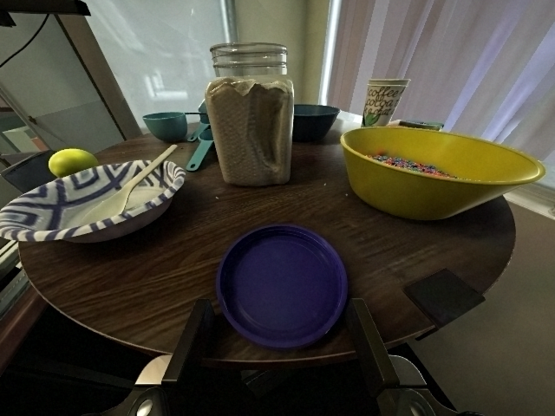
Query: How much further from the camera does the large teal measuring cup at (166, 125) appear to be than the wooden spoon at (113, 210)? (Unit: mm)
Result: Close to 190 mm.
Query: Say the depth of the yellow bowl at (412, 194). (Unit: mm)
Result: It's 151 mm away.
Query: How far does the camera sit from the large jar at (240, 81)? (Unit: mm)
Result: Looks like 168 mm.
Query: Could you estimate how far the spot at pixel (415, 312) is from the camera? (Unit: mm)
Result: Depth: 114 mm.
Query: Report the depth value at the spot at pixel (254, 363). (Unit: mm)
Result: I'd say 96 mm.
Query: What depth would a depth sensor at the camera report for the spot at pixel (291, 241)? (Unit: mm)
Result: 162 mm, roughly.
